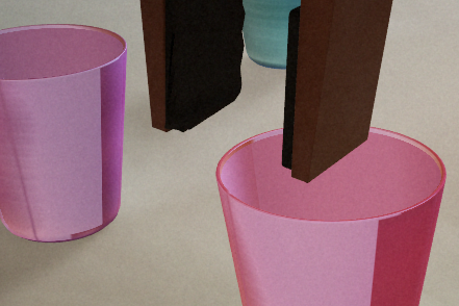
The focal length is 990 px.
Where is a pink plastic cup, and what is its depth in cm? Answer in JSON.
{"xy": [325, 288], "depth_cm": 30.7}
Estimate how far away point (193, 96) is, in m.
0.228
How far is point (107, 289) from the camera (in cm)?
41.6
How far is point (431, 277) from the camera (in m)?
0.426
